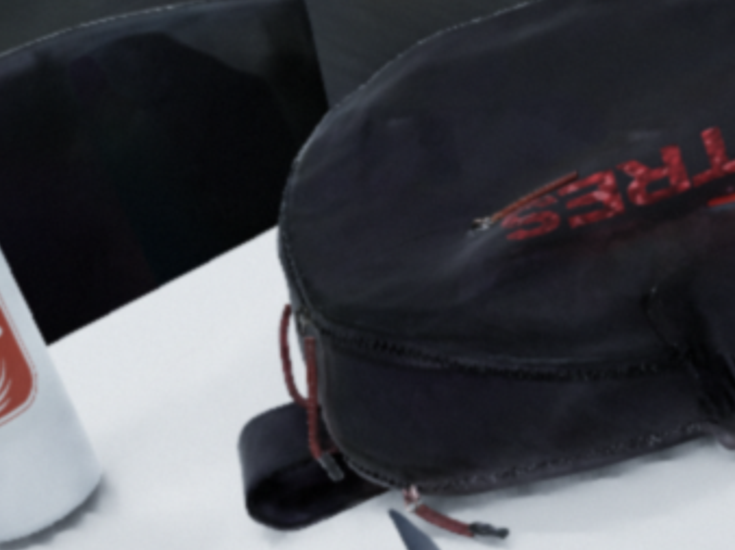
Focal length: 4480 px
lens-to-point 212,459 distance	2.5 m
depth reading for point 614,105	2.3 m
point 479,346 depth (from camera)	2.3 m
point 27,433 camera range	2.5 m
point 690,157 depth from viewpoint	2.3 m
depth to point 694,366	2.3 m
